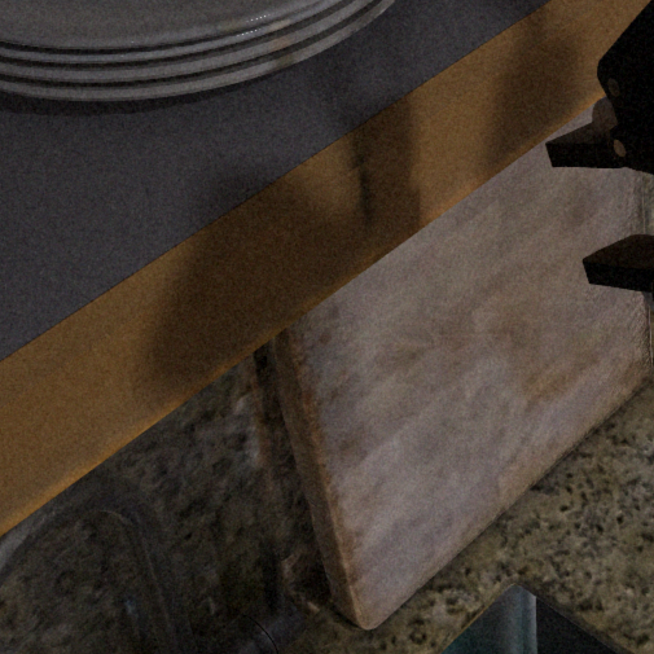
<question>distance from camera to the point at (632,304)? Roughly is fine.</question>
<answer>~48 inches</answer>
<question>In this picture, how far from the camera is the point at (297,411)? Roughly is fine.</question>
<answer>~39 inches</answer>
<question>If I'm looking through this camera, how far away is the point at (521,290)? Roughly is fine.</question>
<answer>~43 inches</answer>
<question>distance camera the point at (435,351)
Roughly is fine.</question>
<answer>~41 inches</answer>
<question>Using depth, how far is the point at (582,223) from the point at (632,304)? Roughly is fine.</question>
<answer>~5 inches</answer>
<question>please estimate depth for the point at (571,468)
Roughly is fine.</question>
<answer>~48 inches</answer>
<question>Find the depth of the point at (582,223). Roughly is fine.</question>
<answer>~44 inches</answer>
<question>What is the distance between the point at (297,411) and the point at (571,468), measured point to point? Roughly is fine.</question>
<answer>~13 inches</answer>
